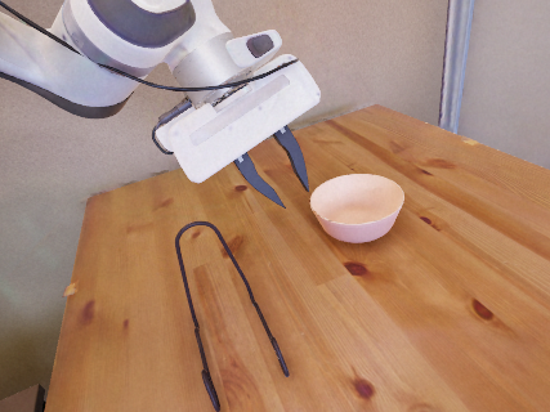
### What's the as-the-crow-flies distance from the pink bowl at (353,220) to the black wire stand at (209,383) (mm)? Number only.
307

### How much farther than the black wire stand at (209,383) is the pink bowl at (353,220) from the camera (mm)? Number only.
205

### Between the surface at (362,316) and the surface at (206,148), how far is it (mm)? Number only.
267

